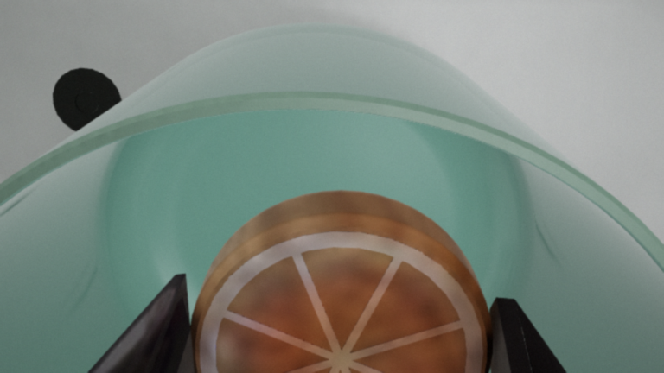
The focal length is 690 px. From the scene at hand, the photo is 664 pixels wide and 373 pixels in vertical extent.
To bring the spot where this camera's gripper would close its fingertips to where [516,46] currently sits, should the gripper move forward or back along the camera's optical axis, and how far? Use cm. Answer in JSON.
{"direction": "forward", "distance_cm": 3.0}

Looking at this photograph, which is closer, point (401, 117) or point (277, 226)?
point (401, 117)

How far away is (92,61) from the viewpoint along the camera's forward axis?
17.1cm

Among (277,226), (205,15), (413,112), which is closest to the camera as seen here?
(413,112)

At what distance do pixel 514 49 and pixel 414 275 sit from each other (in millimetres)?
78

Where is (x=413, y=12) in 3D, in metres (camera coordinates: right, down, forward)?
(0.020, -0.042, 0.167)

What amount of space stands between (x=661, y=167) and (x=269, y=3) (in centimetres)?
11.1

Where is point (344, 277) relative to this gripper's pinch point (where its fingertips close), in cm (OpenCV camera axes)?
(0.1, -1.0, -2.1)

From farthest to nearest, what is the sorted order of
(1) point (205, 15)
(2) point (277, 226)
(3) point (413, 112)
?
(1) point (205, 15), (2) point (277, 226), (3) point (413, 112)

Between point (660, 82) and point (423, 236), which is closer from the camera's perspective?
point (423, 236)

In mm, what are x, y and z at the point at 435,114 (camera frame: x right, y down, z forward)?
(11, -8, 74)

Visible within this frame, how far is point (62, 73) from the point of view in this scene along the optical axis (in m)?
0.172

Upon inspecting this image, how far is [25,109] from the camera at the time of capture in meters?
0.175

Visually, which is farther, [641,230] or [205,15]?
[205,15]

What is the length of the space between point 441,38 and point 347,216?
0.236 ft

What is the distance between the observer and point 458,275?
11.8 cm

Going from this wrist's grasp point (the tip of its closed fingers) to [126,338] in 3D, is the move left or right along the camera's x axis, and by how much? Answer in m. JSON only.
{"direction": "left", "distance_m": 0.035}

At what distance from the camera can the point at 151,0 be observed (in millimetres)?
166

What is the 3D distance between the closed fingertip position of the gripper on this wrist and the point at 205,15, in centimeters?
8.0

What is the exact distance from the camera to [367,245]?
0.381ft

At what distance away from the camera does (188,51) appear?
0.170 metres

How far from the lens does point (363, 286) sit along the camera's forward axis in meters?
0.119

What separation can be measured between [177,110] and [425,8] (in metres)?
0.107

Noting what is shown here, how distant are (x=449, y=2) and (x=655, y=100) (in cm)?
6.0

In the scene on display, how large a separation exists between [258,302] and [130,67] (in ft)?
0.265

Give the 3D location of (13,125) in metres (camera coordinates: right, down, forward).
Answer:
(-0.082, -0.016, 0.177)

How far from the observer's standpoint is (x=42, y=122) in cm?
17.7
